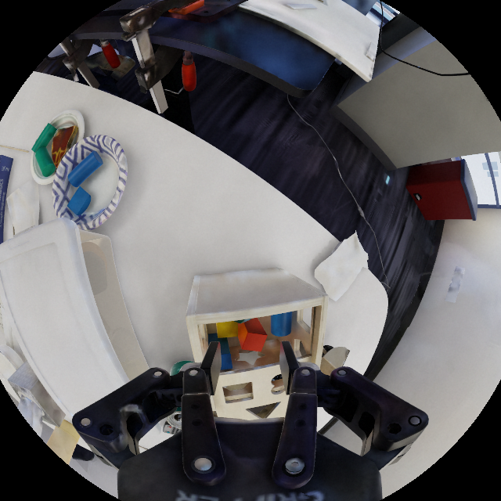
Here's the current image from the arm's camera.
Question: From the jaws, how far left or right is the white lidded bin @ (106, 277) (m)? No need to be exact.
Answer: Left 0.20 m

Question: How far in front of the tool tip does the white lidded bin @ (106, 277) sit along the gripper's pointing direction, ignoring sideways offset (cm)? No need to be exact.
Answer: 8 cm

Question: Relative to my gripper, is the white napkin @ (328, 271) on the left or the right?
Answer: Right

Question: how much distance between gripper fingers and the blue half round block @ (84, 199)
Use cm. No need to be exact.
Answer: 31 cm

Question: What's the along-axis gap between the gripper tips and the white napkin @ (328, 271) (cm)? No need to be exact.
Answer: 19 cm

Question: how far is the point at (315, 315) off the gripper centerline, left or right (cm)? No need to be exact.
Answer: Right 7 cm

